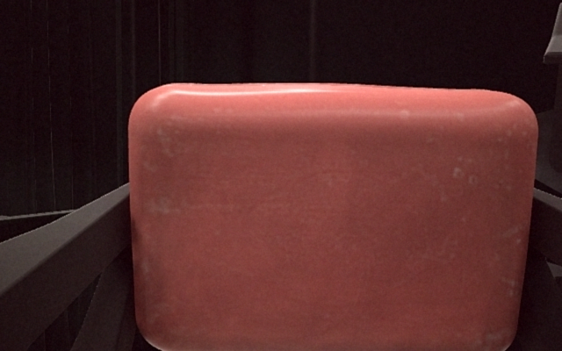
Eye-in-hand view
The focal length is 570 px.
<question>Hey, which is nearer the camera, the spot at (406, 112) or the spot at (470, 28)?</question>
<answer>The spot at (406, 112).</answer>
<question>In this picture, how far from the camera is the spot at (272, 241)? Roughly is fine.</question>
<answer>11 cm.</answer>
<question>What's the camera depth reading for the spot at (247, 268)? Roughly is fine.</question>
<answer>11 cm.</answer>
